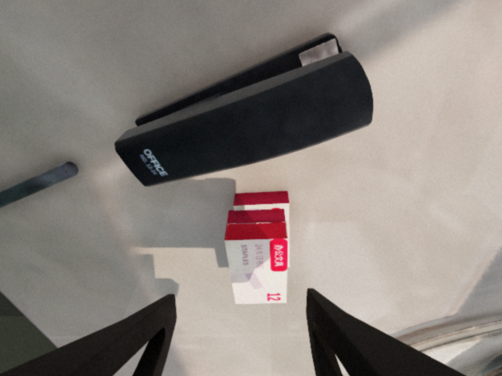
### How far forward along the gripper's pointing direction does the staple box seen at (265, 259) sit relative to the gripper's fingertips (centimeters)?
4.5 cm

### Estimate the left/right move needed to align the gripper with the staple box seen at (265, 259). Measure in centimeters.
right by 1.2 cm

### I'm teleoperating. How do I nudge the gripper in its own frame to get to the spot at (203, 169) (centimeters)?
left by 1.8 cm / up by 6.1 cm / forward by 1.6 cm

### How far in front of the end effector tip, along its axis, is the spot at (162, 132) (centimeters)?
1.4 cm

